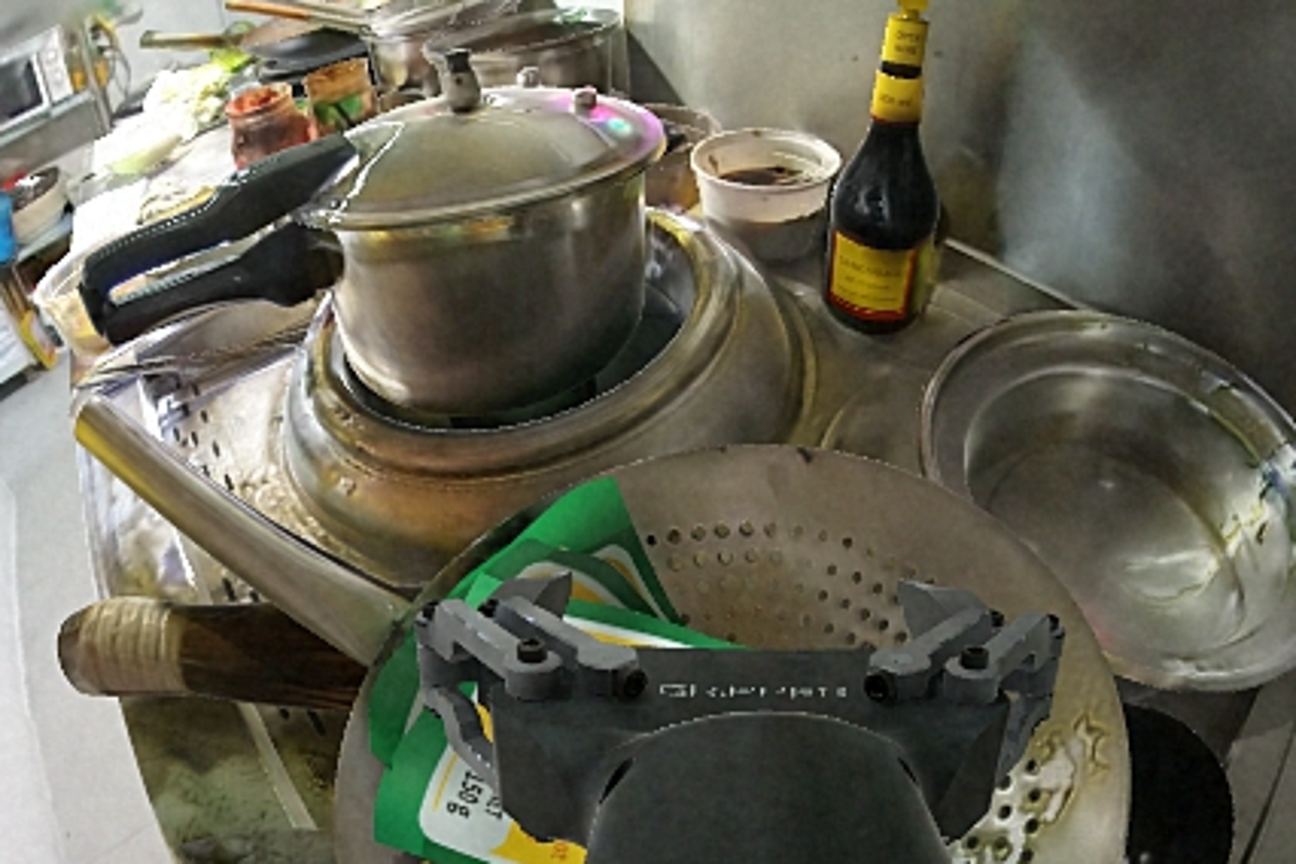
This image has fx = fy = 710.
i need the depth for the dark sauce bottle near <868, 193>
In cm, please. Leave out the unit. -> 52.2
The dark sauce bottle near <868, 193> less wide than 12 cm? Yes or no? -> yes
